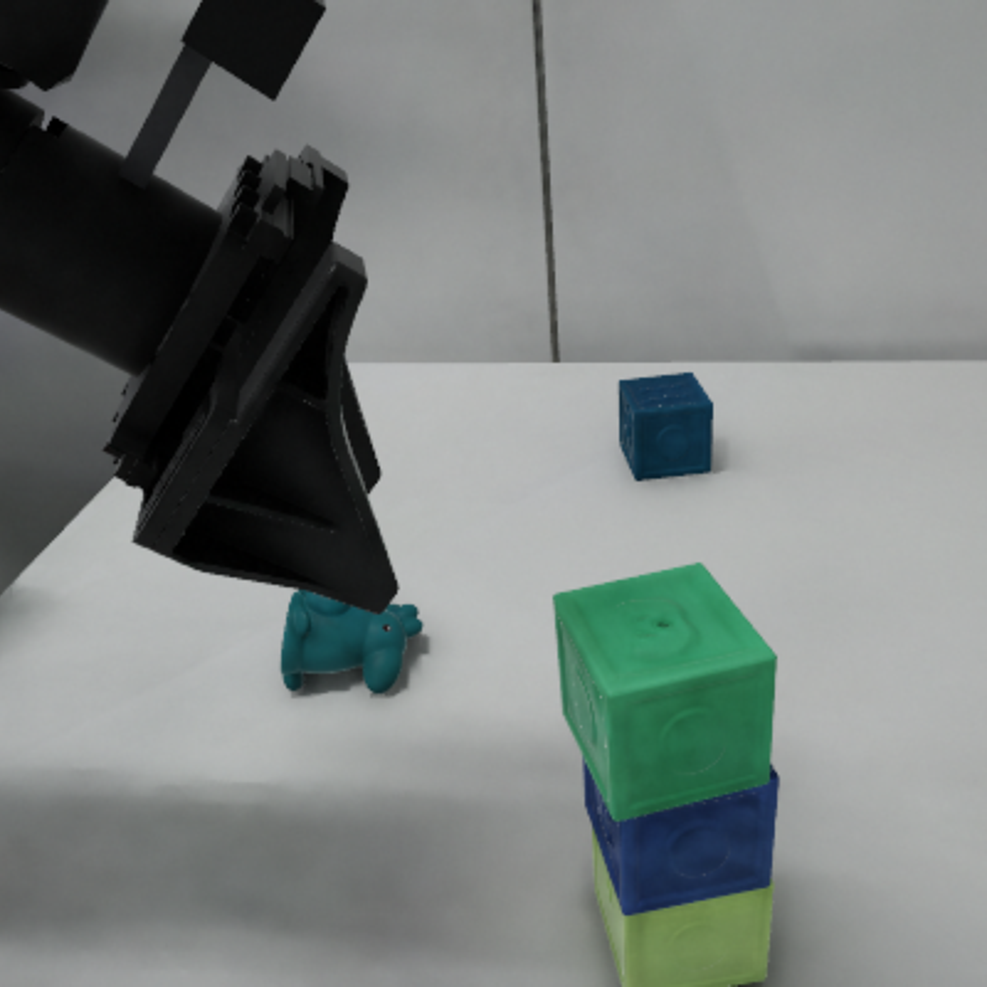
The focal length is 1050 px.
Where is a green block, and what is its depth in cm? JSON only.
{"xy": [660, 664], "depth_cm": 31.3}
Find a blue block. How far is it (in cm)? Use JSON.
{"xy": [667, 435], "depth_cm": 70.7}
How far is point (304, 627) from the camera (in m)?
0.55
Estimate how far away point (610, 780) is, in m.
0.32
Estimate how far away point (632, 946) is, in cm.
37.5
